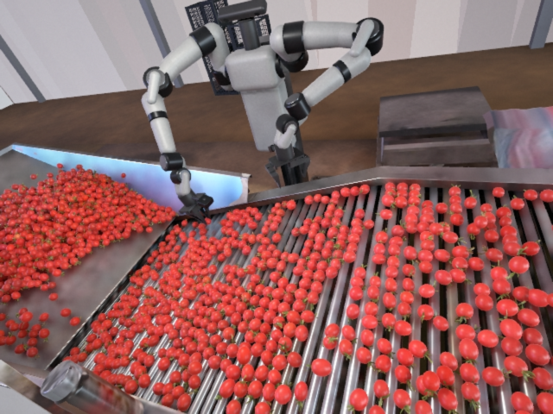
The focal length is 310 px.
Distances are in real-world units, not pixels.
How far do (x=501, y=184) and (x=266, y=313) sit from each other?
0.657m

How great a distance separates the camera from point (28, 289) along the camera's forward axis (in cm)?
112.7

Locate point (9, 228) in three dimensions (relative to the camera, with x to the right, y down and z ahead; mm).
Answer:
(-1039, 86, 1186)

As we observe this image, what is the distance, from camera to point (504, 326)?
510mm

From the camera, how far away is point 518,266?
0.556 metres

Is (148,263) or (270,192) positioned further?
(148,263)

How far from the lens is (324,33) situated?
0.903 m

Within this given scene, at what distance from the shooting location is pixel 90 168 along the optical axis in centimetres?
158.1

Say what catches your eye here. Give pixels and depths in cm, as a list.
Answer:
- loose red cherry tomatoes (295, 360): 57.1 cm
- grey steel rail (484, 178): 78.0 cm

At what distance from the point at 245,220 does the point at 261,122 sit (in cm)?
42.7

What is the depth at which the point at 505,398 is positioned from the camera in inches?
17.88

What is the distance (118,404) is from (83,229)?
881mm

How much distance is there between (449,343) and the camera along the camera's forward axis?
531 mm

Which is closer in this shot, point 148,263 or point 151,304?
point 151,304

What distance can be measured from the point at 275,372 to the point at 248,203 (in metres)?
0.668

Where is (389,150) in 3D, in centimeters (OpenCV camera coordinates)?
(78.1, -39.2, 211.7)

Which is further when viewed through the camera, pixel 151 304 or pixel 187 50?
pixel 187 50

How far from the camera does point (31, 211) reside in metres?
1.250
